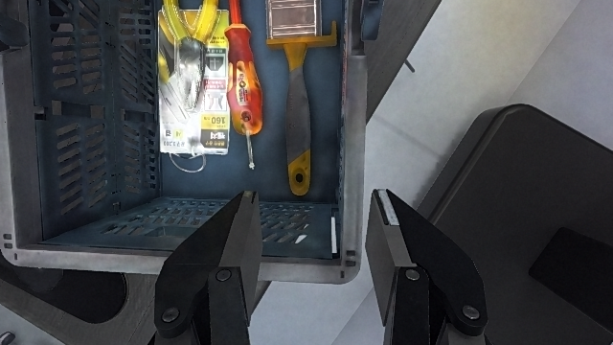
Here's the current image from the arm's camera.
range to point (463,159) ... 81 centimetres
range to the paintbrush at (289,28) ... 28 centimetres
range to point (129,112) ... 27 centimetres
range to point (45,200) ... 19 centimetres
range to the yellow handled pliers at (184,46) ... 29 centimetres
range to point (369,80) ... 30 centimetres
